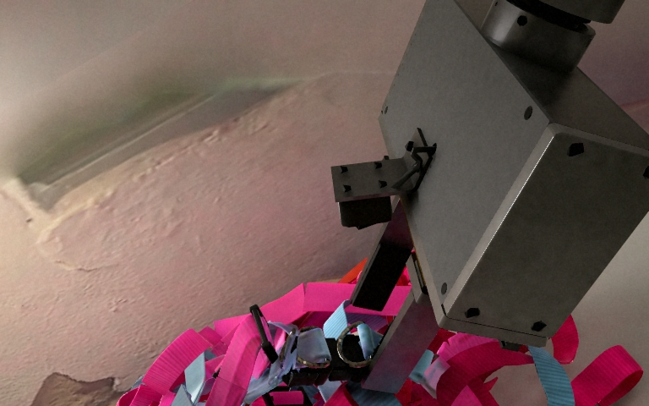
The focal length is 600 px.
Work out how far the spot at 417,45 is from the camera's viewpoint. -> 12.1 in
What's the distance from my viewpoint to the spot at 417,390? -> 15.7 in
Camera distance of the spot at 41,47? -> 19.2 in
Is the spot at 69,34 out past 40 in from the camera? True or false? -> false
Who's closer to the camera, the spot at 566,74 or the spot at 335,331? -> the spot at 566,74
